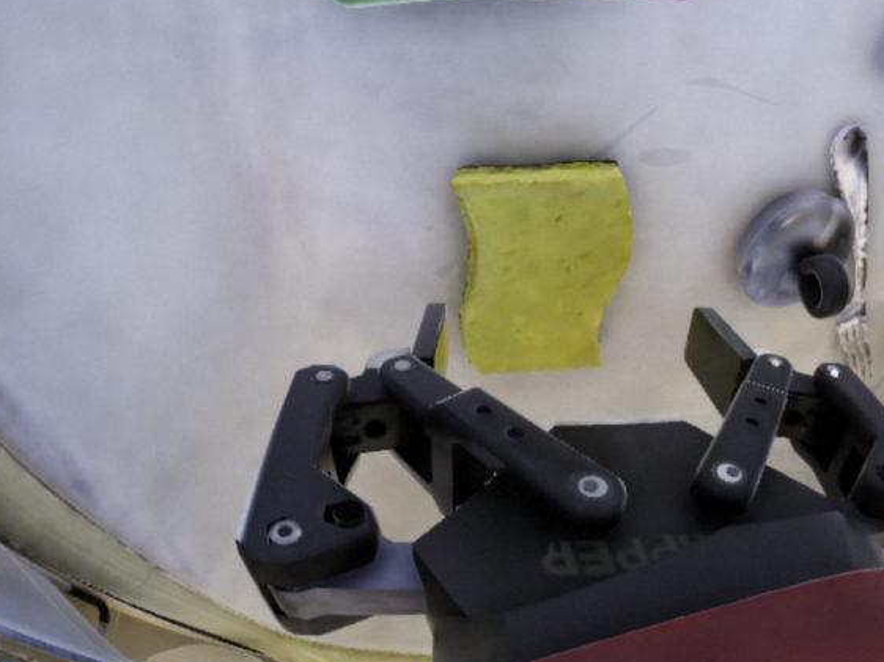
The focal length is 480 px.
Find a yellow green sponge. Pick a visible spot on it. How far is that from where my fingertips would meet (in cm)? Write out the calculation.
Where the fingertips would meet: at (567, 315), depth ~ 17.3 cm
Yellow green sponge: at (548, 252), depth ~ 20.7 cm
Forward = object depth - fingertip depth = 20.7 - 17.3 = 3.4 cm
Right of the fingertips ~ -0.3 cm
Down from the fingertips ~ -2.5 cm
Total distance = sqrt(forward**2 + right**2 + down**2) = sqrt(3.4**2 + (-0.3)**2 + (-2.5)**2) = 4.2 cm
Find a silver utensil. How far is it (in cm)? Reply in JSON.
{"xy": [856, 148], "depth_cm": 18.8}
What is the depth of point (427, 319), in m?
0.143
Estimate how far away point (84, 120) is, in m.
0.087
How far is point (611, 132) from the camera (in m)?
0.192
